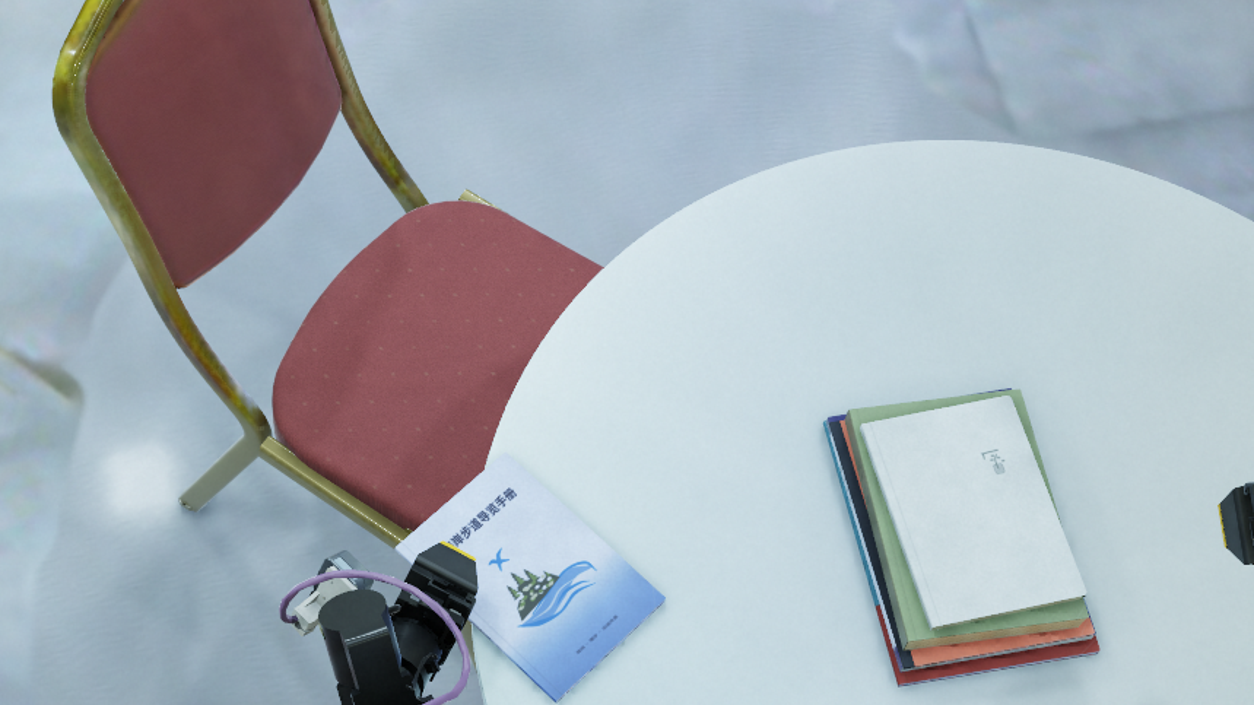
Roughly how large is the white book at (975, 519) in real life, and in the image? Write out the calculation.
Actual span: about 21.1 cm
Endpoints: (937, 408), (1009, 614)
Apparent span = sqrt((1009 - 937)^2 + (614 - 408)^2) = 218 px
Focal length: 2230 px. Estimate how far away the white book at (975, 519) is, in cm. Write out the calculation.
Depth = focal length * actual span / apparent span = 2230 * 21.1 / 218 = 215.8 cm
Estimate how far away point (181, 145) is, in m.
2.321
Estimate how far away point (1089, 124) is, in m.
3.253
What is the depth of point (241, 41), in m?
2.329
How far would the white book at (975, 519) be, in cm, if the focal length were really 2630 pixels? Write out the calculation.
Depth = focal length * actual span / apparent span = 2630 * 21.1 / 218 = 254.6 cm
